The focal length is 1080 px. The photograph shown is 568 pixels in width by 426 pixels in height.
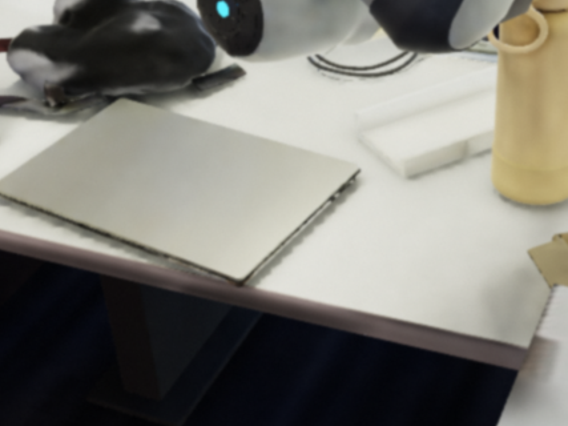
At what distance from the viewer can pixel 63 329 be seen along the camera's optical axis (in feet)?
7.122

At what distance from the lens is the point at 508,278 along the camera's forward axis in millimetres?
1022

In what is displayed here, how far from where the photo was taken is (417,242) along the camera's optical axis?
107.8 centimetres

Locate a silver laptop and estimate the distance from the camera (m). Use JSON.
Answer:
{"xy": [165, 164], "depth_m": 1.199}

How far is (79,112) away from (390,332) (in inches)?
21.82

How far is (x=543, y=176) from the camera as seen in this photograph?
1.089 metres

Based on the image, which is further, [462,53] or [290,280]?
[462,53]

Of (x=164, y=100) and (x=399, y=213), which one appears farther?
(x=164, y=100)

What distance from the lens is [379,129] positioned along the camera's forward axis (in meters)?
1.246

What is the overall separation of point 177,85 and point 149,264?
1.111 feet

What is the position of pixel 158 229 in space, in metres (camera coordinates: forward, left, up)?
(1.096, 0.127, -0.017)

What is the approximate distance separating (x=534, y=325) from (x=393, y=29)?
39.6 cm

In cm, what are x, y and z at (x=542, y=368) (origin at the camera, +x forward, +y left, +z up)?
(69.8, -16.6, -10.0)

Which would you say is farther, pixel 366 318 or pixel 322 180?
pixel 322 180

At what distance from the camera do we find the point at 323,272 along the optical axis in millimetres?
1049

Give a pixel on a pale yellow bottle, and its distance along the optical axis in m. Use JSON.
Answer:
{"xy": [542, 140], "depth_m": 1.067}

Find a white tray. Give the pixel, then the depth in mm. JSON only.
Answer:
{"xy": [452, 104], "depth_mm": 1281}

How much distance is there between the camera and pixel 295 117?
1.300m

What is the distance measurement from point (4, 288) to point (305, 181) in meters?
1.270

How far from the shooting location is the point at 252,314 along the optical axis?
2.150 meters
